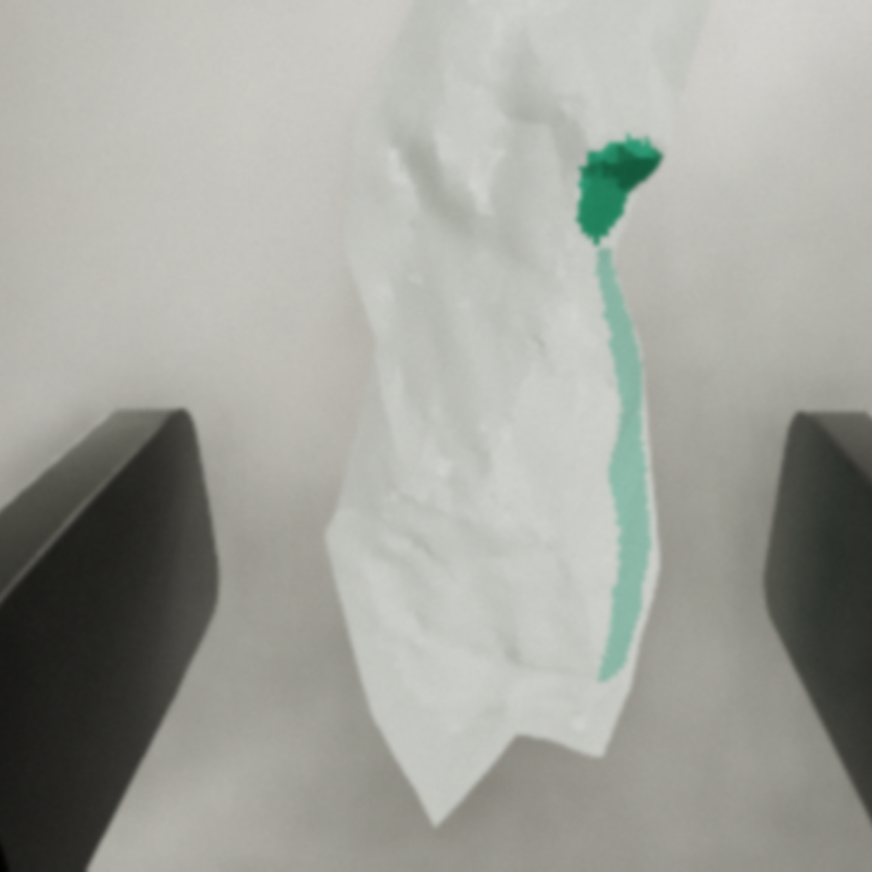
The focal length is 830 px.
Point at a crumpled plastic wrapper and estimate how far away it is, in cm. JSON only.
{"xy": [534, 398], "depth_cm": 6.7}
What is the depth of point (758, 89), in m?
0.080
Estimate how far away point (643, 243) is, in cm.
8.6
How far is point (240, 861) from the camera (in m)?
0.123
